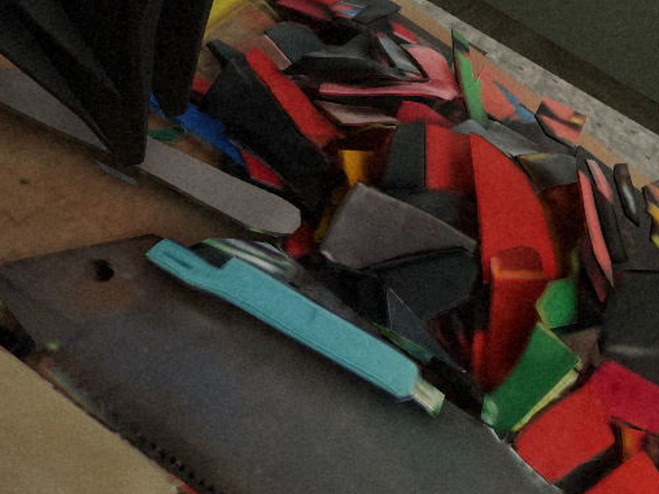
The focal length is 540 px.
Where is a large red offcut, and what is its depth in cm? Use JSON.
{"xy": [507, 219], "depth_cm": 26.9}
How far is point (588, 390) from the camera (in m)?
0.241
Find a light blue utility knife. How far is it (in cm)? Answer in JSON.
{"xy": [404, 383], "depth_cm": 22.6}
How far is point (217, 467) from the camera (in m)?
0.193
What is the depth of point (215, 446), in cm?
19.7
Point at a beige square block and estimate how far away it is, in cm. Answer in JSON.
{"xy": [7, 464], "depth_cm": 15.8}
